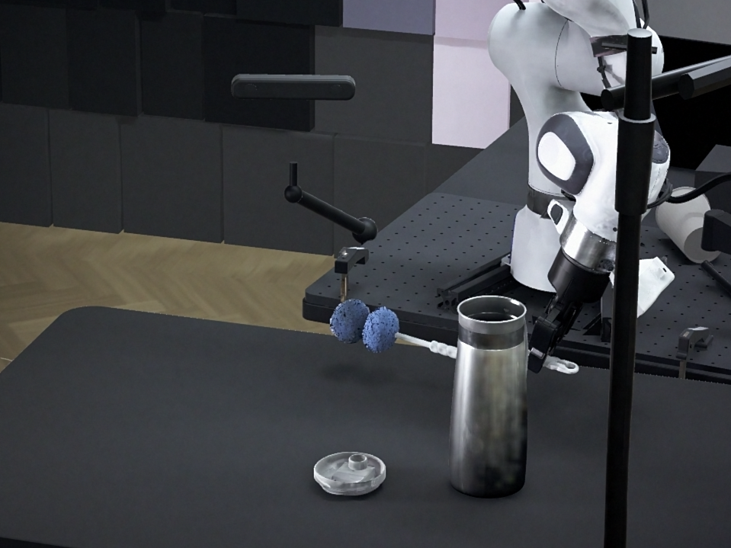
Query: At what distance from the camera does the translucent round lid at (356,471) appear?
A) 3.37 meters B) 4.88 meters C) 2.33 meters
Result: A)
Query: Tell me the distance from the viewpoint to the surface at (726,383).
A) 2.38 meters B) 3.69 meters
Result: B)
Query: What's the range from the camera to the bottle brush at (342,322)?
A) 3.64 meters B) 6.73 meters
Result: A)
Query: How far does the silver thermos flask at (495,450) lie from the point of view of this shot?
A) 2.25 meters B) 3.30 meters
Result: B)
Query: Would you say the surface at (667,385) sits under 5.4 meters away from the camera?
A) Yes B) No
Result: A)
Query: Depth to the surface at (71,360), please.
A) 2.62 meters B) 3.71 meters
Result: B)
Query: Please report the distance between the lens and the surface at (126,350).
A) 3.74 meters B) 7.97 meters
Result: A)
